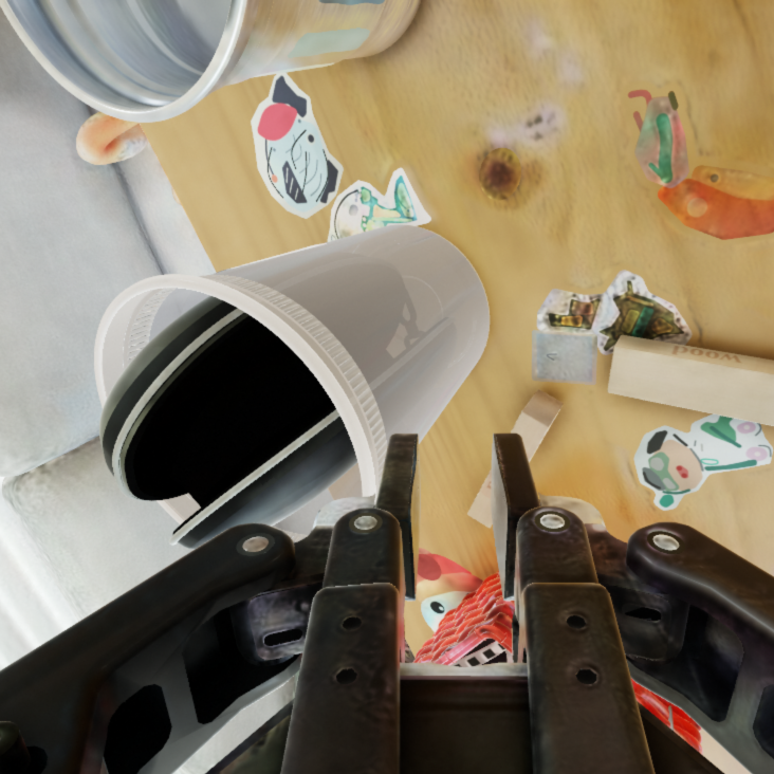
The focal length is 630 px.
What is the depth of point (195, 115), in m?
0.323
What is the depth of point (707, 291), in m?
0.256
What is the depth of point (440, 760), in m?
0.071
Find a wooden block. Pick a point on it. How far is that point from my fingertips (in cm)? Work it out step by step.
Where the fingertips would meet: at (455, 468), depth: about 15.6 cm
Wooden block: at (725, 384), depth: about 25.6 cm
Ahead = object depth - fingertip depth = 25.6 - 15.6 = 10.0 cm
Right of the fingertips: about 11.2 cm
Down from the fingertips: about -2.7 cm
Straight-line distance = sqrt(ahead^2 + right^2 + down^2) = sqrt(10.0^2 + 11.2^2 + (-2.7)^2) = 15.3 cm
